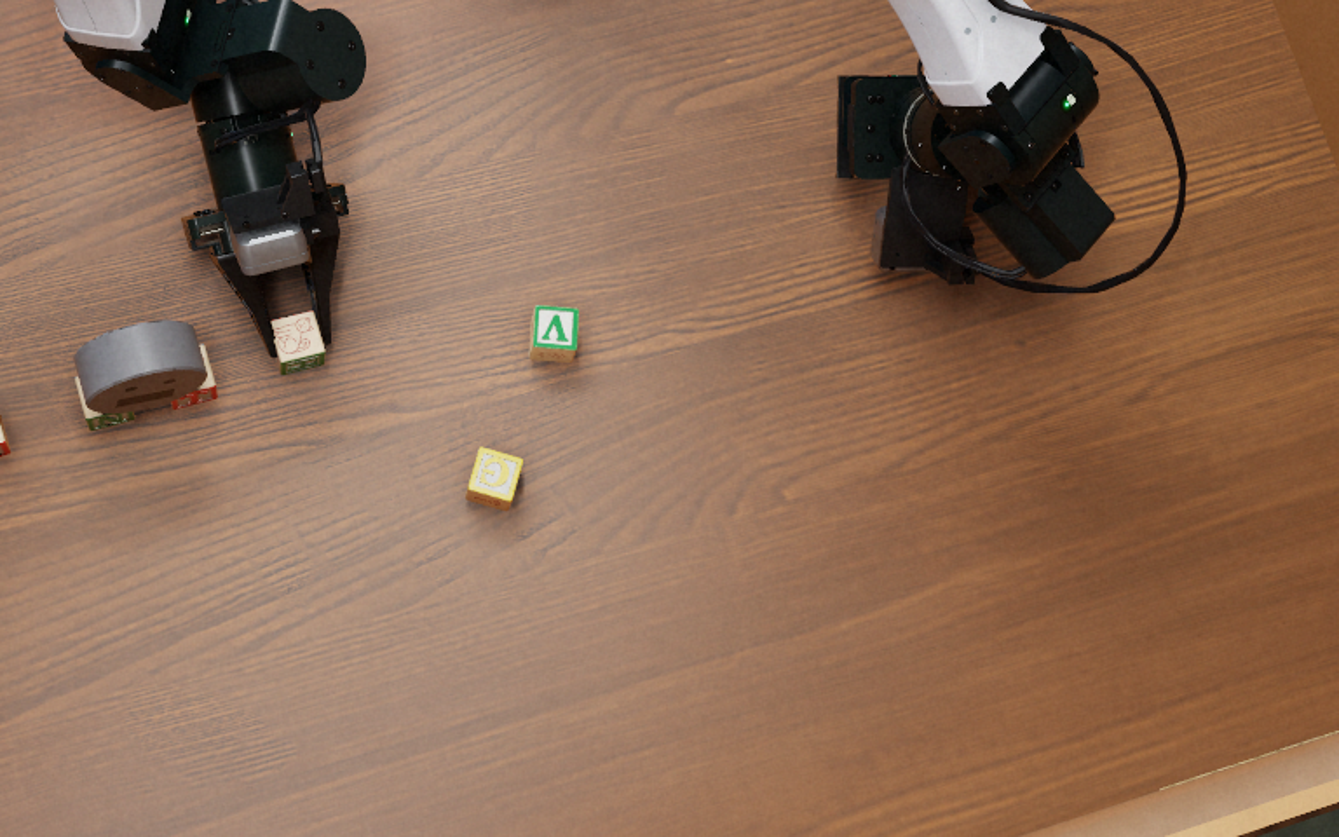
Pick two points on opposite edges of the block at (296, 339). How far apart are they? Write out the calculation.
Physical span ≈ 3.8 cm
Edges: (290, 315), (304, 369)
Span in the image = √((304 − 290)² + (369 − 315)²) = 56 px
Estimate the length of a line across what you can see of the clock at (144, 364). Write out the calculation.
Physical span ≈ 7.5 cm
Edges: (80, 382), (200, 350)
Span in the image = √((200 − 80)² + (382 − 350)²) = 124 px
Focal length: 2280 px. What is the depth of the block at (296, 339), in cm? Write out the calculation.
Depth = focal length × physical span / span in the image = 2280 × 3.8 / 56 = 154.7 cm
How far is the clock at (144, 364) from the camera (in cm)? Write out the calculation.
Depth = focal length × physical span / span in the image = 2280 × 7.5 / 124 = 137.9 cm
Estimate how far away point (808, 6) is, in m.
1.621
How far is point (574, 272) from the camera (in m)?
1.543
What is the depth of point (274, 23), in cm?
136.6
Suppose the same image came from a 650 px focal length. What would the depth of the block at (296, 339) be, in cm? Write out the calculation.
Depth = focal length × physical span / span in the image = 650 × 3.8 / 56 = 44.1 cm
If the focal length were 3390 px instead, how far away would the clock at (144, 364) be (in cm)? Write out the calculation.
Depth = focal length × physical span / span in the image = 3390 × 7.5 / 124 = 205.0 cm
